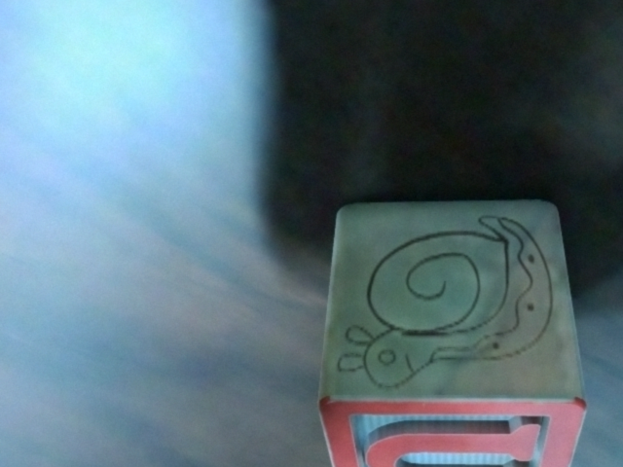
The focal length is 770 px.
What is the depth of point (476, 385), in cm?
8.4
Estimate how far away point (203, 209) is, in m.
0.107
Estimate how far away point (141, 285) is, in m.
0.121
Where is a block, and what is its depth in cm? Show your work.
Position in the image: (413, 370)
Edge pixels: (322, 354), (579, 354)
Span in pixels = 579 - 322 = 257 px
Actual span ≈ 2.9 cm
Depth = focal length · actual span / span in pixels = 770 · 2.9 / 257 = 8.7 cm
